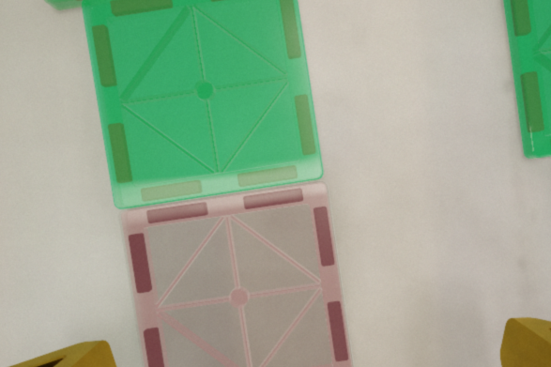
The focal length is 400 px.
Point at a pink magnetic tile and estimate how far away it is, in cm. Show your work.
Location: (267, 315)
Endpoints: (134, 313), (342, 283)
Size in the image = √((342 - 134)² + (313 - 283)²) = 210 px
Actual size ≈ 7.4 cm
Depth = focal length · actual size / size in the image = 400 · 7.4 / 210 = 14.1 cm
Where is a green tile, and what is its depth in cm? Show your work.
Location: (208, 115)
Endpoints: (97, 104), (308, 72)
Size in the image = √((308 - 97)² + (104 - 72)²) = 213 px
Actual size ≈ 7.4 cm
Depth = focal length · actual size / size in the image = 400 · 7.4 / 213 = 13.9 cm
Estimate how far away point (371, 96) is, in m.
0.145
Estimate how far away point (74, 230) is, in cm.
14.6
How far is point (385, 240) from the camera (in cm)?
14.7
